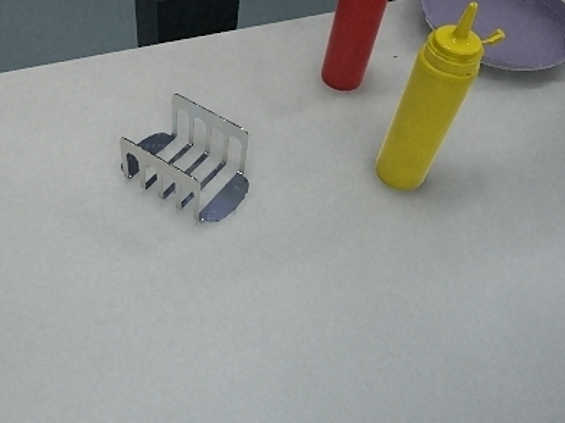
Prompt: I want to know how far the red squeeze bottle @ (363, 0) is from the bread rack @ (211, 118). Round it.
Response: roughly 18 centimeters

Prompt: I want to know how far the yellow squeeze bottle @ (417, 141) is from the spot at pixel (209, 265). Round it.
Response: roughly 20 centimeters

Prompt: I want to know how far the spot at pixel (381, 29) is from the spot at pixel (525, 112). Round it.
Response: roughly 19 centimeters

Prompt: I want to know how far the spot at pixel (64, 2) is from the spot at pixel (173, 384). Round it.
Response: roughly 173 centimeters

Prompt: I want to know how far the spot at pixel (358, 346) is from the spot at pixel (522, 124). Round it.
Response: roughly 33 centimeters

